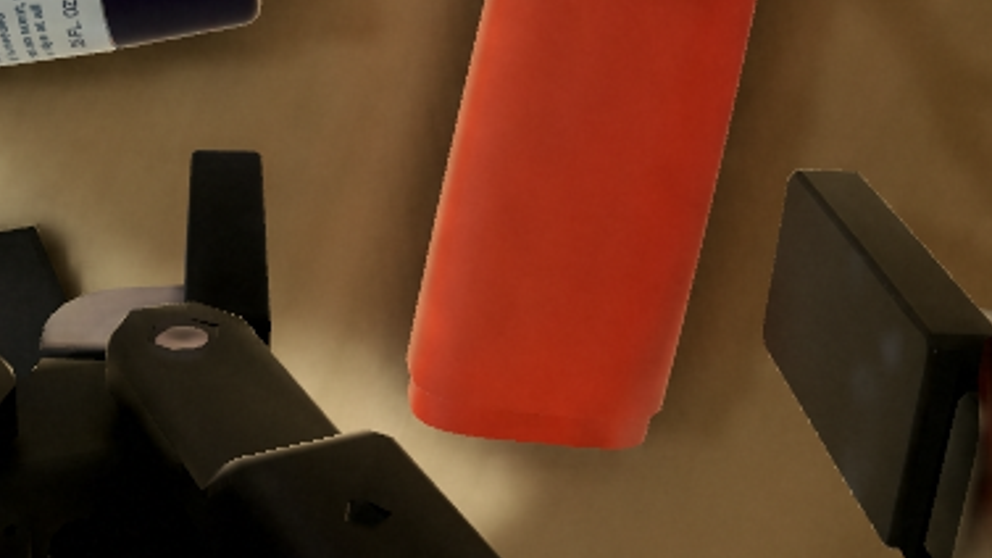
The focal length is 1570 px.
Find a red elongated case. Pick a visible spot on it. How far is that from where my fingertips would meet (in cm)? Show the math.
Where the fingertips would meet: pixel (512, 229), depth ≈ 17.1 cm
Red elongated case: pixel (572, 301), depth ≈ 24.2 cm
Ahead = object depth − fingertip depth = 24.2 − 17.1 = 7.1 cm
Right of the fingertips ≈ 1.8 cm
Down from the fingertips ≈ 1.7 cm
Straight-line distance = √(ahead² + right² + down²) = √(7.1² + 1.8² + 1.7²) = 7.5 cm
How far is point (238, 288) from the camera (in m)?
0.133
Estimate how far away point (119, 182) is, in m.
0.251
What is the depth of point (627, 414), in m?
0.251
